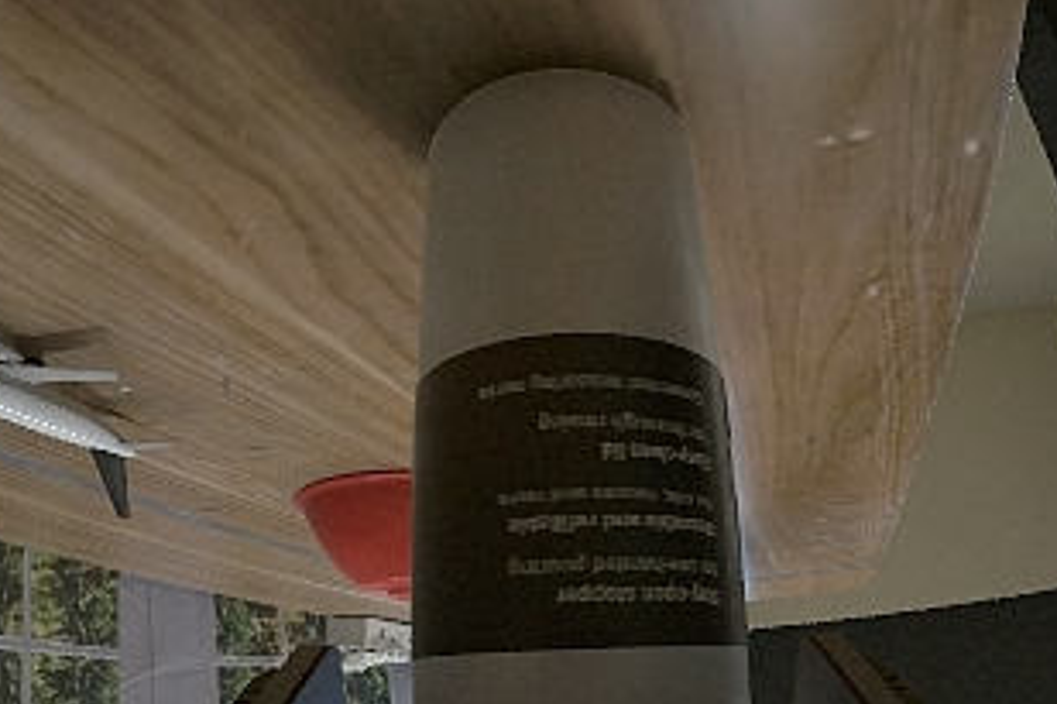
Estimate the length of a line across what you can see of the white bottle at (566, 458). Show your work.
Actual span ≈ 5.6 cm
Edges: (412, 458), (734, 458)
Span in the image = 734 - 412 = 322 px
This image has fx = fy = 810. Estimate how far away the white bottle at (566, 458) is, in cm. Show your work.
Depth = focal length * actual span / span in the image = 810 * 5.6 / 322 = 14.1 cm
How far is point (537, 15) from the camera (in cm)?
14.2
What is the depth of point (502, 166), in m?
0.146
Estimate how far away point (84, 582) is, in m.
0.709
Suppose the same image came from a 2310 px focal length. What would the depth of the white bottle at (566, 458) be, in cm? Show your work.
Depth = focal length * actual span / span in the image = 2310 * 5.6 / 322 = 40.2 cm
